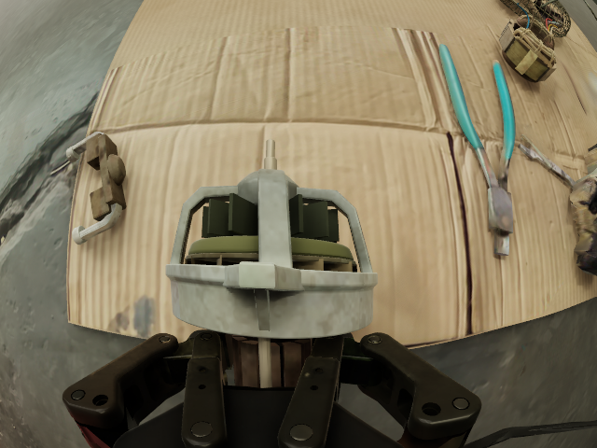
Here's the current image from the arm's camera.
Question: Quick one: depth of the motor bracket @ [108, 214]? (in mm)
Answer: 181

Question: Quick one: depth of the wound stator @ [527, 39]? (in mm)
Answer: 197

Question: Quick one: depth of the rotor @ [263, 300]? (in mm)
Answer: 78

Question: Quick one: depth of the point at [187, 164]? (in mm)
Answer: 210

